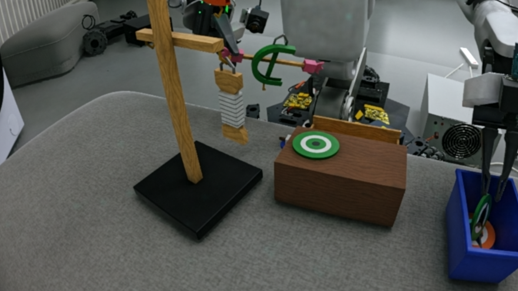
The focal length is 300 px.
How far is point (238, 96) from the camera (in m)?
0.292
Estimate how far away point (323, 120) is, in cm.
45.4
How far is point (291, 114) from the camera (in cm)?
123.3
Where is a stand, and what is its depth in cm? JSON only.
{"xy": [220, 178], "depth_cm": 37.5}
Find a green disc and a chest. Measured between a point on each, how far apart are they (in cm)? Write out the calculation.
Green disc: at (306, 147), depth ≈ 35.2 cm
Chest: at (314, 186), depth ≈ 32.8 cm
Difference in the image plane ≈ 4.1 cm
Depth difference = 35.2 - 32.8 = 2.4 cm
Straight-line distance = sqrt(difference in the image plane^2 + depth difference^2) = sqrt(4.1^2 + 2.4^2) = 4.8 cm
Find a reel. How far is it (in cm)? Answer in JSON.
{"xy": [230, 118], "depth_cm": 30.4}
